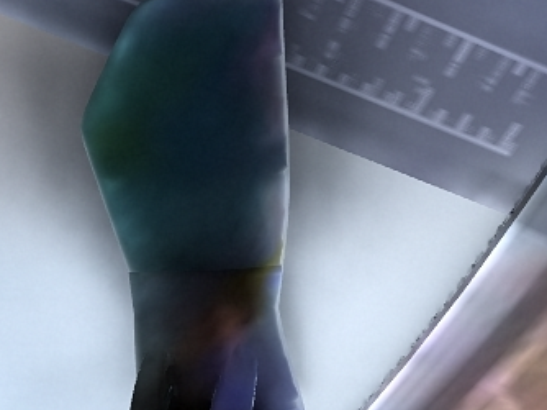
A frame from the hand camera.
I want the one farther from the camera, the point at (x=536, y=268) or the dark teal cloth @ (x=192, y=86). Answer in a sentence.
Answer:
When the point at (x=536, y=268) and the dark teal cloth @ (x=192, y=86) are compared by camera distance, the farther is the point at (x=536, y=268).
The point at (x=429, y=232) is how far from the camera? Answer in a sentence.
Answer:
The camera sees the point at (x=429, y=232) at a depth of 0.177m.
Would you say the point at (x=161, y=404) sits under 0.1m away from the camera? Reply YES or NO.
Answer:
NO
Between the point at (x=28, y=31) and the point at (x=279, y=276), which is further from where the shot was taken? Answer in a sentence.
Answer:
In terms of distance to the camera, between the point at (x=279, y=276) and the point at (x=28, y=31) the larger belongs to the point at (x=279, y=276).
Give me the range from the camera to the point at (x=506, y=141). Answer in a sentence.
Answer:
The range from the camera to the point at (x=506, y=141) is 0.163m.
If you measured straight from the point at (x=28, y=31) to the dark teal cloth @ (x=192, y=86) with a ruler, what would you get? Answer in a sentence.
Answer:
Measured point to point, the point at (x=28, y=31) and the dark teal cloth @ (x=192, y=86) are 0.048m apart.
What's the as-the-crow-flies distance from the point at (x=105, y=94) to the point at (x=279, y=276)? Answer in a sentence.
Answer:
In the real scene, the point at (x=105, y=94) and the point at (x=279, y=276) are separated by 0.073m, point to point.
